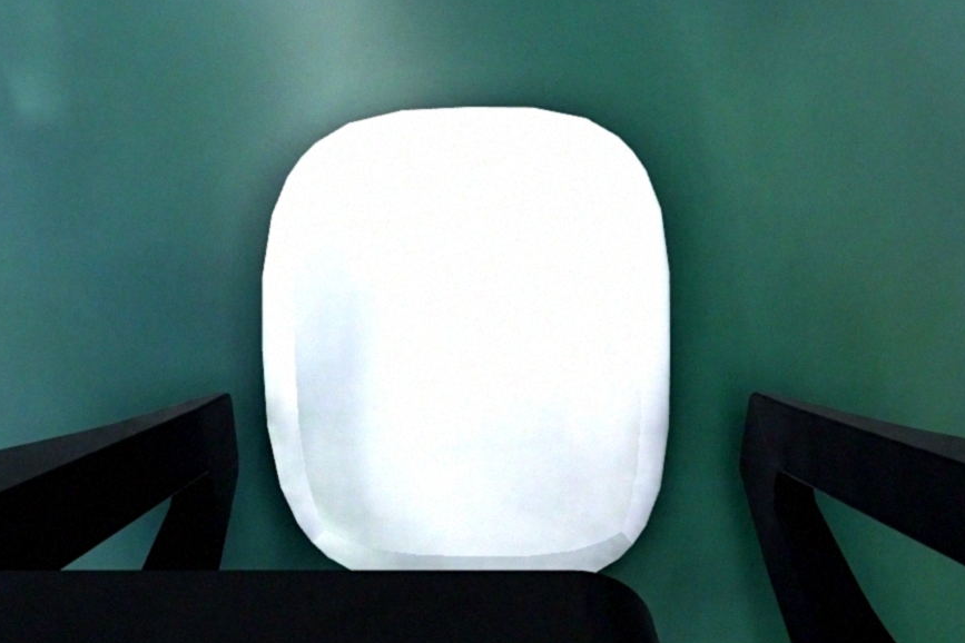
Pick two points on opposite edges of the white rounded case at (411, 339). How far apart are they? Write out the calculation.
Real size ≈ 6.5 cm
Endpoints: (262, 339), (670, 339)
Apparent size = 670 - 262 = 408 px
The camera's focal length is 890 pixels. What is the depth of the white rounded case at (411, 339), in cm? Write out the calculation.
Distance = focal length × real size / apparent size = 890 × 6.5 / 408 = 14.2 cm
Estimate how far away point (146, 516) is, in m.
0.163
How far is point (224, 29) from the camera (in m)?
0.156
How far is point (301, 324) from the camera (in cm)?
13.9
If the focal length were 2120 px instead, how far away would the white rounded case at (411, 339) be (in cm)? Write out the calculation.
Distance = focal length × real size / apparent size = 2120 × 6.5 / 408 = 33.8 cm
